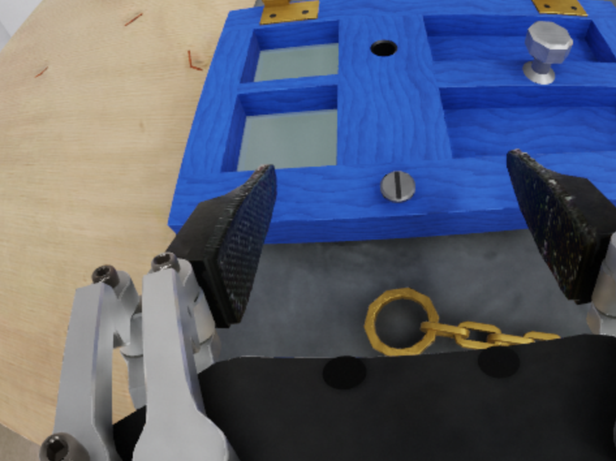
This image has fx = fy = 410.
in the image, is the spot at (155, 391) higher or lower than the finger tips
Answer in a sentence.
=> In the image, the spot at (155, 391) appears lower than the finger tips.
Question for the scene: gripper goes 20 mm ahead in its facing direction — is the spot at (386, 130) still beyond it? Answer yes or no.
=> yes
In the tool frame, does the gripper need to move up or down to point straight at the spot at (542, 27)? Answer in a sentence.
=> To aim directly at the spot at (542, 27), the end effector must shift, in its own frame, up.
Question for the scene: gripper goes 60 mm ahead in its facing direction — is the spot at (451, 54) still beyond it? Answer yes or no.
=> yes
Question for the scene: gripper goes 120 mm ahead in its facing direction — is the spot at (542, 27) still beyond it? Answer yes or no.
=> no
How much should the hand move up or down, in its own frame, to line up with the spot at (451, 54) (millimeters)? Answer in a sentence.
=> In the gripper's frame, the spot at (451, 54) sits relative to its pointing line, up or down, at 23 mm up.
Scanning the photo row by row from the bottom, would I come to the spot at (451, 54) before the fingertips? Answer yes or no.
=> No.
